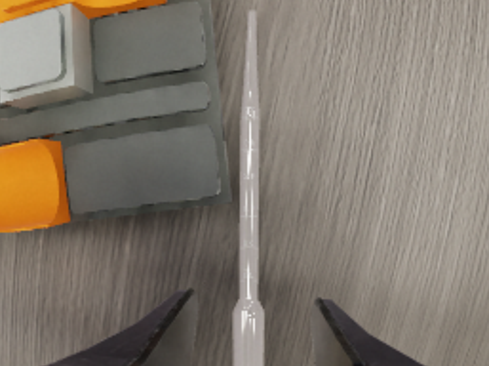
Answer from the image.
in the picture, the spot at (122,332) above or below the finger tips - below
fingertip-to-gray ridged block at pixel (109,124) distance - 0.082 meters
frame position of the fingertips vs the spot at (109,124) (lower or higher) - lower
